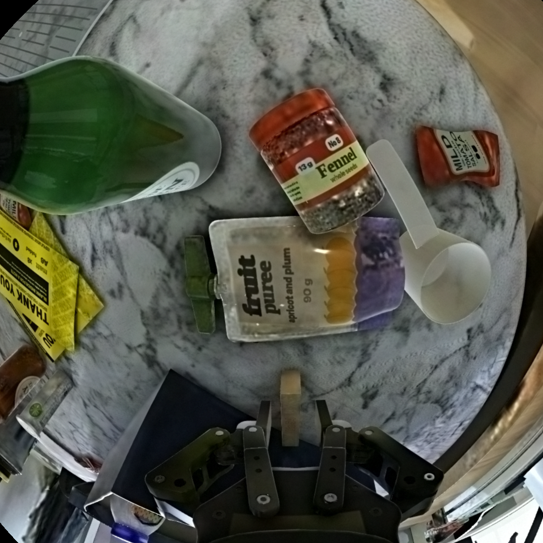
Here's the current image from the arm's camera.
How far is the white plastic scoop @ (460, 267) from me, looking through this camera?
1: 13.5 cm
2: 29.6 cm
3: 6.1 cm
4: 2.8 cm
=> 1
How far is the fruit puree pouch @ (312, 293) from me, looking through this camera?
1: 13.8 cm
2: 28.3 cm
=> 1
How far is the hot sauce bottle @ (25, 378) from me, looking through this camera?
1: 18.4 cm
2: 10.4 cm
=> 1
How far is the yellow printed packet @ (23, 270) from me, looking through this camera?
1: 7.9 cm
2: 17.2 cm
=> 2
